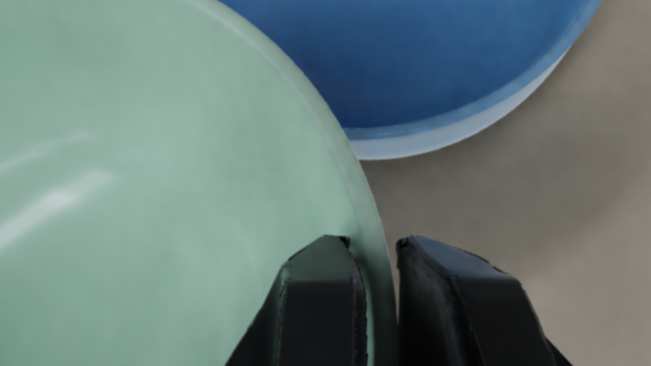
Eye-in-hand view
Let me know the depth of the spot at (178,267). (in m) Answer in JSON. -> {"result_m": 0.153}
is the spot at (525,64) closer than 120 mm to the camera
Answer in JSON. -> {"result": false}
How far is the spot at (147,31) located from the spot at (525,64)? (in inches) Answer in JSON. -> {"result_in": 5.2}
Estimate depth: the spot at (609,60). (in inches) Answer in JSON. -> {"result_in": 9.6}
